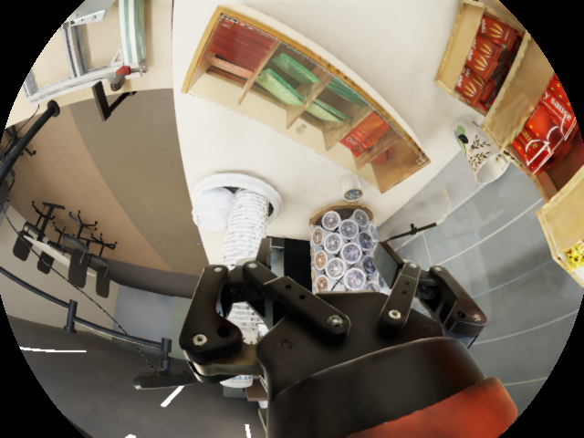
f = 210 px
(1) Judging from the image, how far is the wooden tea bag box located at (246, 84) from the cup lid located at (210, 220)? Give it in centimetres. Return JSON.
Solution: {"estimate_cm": 33.0}
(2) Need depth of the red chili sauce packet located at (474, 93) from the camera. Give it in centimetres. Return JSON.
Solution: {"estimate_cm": 17.9}
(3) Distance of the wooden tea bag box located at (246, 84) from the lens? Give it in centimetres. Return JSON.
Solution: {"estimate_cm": 18.7}
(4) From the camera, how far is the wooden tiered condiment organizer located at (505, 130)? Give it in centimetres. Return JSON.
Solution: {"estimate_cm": 12.8}
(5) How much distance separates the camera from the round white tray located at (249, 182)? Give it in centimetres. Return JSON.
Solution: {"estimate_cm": 44.4}
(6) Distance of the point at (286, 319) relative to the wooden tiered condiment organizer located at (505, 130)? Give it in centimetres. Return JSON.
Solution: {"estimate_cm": 28.6}
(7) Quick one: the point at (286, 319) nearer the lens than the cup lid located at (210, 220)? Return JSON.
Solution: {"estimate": true}
